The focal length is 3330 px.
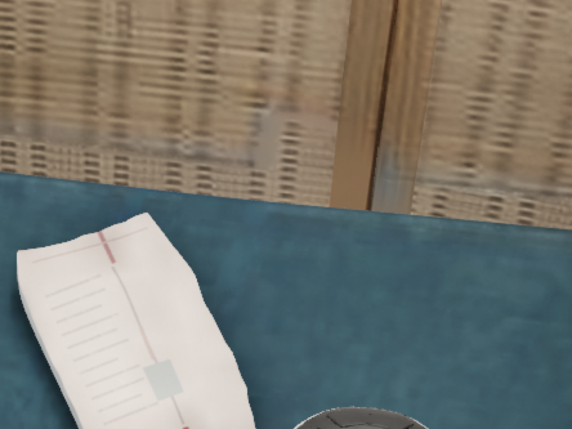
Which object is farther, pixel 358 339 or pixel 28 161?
pixel 28 161

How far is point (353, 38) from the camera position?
2343 mm

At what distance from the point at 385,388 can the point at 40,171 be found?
26.66 inches

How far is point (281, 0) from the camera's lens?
7.617ft

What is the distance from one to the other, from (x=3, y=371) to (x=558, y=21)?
1.915 ft

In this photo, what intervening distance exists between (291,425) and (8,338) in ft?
0.559

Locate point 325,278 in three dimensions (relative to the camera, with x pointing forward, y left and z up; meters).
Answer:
(1.936, -0.023, -0.037)

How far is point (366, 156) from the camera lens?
2455 millimetres

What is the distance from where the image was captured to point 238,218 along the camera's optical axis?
1956mm

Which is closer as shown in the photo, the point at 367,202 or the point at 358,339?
the point at 358,339

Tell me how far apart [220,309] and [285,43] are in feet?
1.559

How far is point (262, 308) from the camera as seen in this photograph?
192.2 centimetres

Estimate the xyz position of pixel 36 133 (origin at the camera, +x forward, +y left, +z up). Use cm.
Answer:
(247.6, 18.6, 6.0)

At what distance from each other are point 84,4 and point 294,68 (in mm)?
158

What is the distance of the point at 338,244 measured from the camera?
195.0cm

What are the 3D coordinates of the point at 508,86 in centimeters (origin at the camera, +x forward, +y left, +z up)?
(236.7, -15.8, 9.1)

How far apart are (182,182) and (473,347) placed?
2.056ft

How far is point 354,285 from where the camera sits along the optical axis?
76.17 inches

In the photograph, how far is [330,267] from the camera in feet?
6.367

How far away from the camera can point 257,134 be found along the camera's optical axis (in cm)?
244.8
